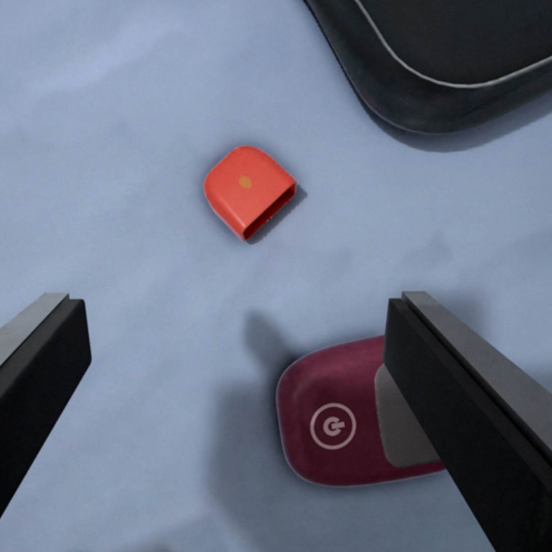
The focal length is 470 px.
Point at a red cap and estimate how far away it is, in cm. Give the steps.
Pixel: (239, 206)
Opposite edges: (218, 216), (275, 160)
Size in the image = √((275 - 218)² + (216 - 160)²) = 80 px
Real size ≈ 2.8 cm
Distance from the camera = focal length × real size / size in the image = 470 × 2.8 / 80 = 16.4 cm
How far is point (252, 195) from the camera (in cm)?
16.3
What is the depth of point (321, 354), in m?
0.174
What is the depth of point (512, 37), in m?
0.175
